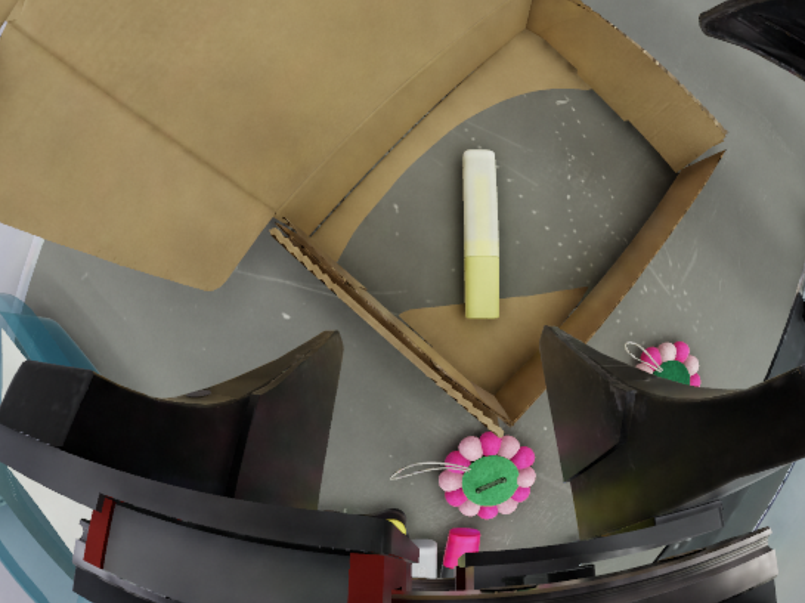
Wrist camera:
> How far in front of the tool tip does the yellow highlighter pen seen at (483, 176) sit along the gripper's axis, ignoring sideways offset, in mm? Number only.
148
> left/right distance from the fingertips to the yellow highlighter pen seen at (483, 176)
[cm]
3.5 right
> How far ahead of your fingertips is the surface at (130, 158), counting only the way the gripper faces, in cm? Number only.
2.9
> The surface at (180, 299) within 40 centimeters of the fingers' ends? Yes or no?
yes
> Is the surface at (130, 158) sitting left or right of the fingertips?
left
